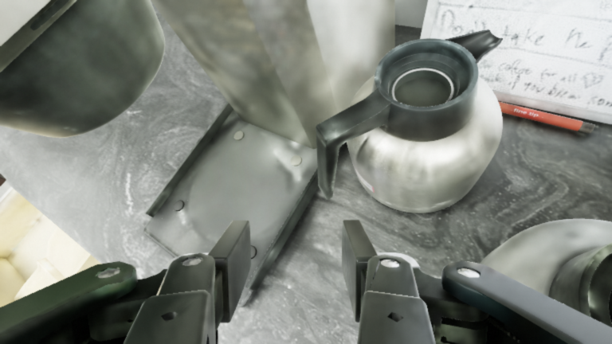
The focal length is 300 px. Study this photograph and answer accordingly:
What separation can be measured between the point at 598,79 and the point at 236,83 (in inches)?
17.01

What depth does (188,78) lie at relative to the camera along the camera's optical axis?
0.62 m

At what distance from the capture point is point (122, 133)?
0.59 meters

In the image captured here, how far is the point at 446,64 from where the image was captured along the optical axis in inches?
11.31

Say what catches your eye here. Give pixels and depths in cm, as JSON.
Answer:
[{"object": "red marker", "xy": [531, 115], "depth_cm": 38.5}, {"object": "silver coffee pot", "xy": [416, 95], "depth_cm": 30.6}]

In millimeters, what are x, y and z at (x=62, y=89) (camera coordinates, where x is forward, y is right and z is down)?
(167, -138, -47)

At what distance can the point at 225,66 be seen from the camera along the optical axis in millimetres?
359

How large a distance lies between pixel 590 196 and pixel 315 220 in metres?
0.32

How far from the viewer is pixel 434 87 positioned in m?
0.30

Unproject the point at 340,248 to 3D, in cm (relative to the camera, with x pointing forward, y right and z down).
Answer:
(38.1, 4.5, 9.8)

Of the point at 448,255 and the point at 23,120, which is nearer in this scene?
the point at 23,120

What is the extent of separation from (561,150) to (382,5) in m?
0.29

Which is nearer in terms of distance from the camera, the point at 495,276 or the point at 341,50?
the point at 495,276

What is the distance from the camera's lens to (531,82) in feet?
1.25

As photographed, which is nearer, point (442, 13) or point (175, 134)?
point (442, 13)

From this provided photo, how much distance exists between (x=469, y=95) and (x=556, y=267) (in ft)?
0.47

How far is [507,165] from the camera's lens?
0.38 m

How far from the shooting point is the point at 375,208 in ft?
1.29
